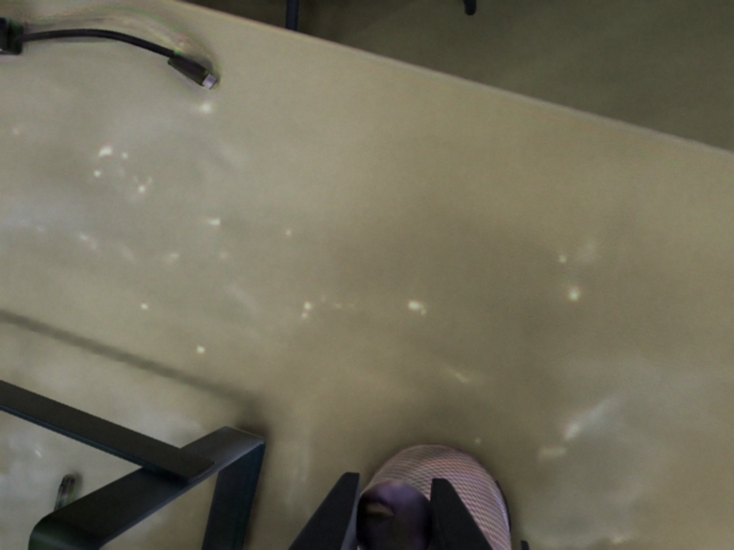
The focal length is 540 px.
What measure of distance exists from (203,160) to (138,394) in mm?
154

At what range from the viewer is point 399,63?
30.7cm

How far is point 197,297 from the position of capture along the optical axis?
0.33 metres

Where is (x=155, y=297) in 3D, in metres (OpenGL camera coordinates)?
(-0.134, -0.014, -0.341)

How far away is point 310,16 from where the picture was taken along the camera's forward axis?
1.13 m

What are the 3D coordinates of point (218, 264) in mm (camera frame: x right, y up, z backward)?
(-91, 6, -331)

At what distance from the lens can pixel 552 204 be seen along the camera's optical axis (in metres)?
0.28

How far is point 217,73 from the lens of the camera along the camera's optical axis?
334mm

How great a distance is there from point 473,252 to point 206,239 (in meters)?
0.16

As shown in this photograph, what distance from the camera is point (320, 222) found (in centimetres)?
31.6

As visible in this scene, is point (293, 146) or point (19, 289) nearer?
point (293, 146)

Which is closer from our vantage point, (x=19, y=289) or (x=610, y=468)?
(x=610, y=468)

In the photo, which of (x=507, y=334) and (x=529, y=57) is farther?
(x=529, y=57)

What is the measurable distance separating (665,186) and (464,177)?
0.10 metres

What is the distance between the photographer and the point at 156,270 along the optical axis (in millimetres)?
341

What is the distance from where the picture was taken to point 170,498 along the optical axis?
0.22m

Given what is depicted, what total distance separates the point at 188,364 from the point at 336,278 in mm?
109
